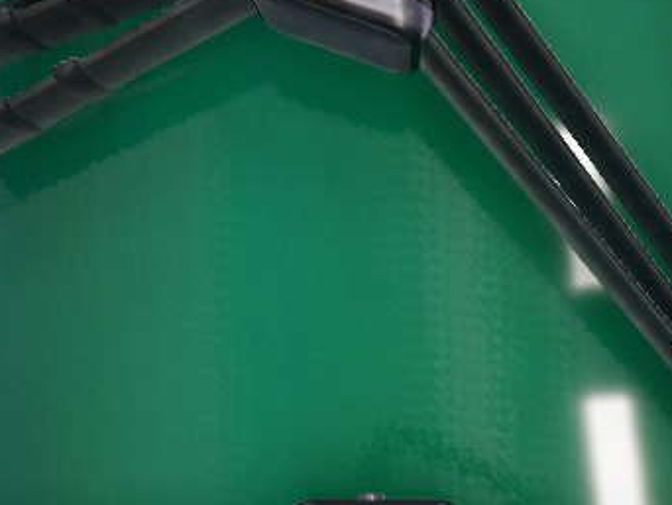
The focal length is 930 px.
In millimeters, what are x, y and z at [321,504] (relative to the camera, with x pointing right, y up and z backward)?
(-3, -52, -193)

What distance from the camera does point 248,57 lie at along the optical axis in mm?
228

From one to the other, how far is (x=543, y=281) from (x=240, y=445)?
0.259 feet

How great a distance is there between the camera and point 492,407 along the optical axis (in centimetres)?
21.0

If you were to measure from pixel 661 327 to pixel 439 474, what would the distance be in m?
0.059

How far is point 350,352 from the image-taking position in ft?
0.701

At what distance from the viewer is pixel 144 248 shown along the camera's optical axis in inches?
8.67

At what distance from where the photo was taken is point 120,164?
0.224 m

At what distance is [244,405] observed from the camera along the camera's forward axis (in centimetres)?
21.3

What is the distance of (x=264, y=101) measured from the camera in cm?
22.6

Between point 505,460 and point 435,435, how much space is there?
1.7 centimetres

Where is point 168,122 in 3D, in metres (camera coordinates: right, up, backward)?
(-0.040, 0.031, -0.225)

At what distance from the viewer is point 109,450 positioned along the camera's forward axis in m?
0.212

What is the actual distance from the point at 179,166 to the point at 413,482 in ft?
0.301

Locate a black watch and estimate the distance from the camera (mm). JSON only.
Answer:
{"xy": [342, 12], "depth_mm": 191}
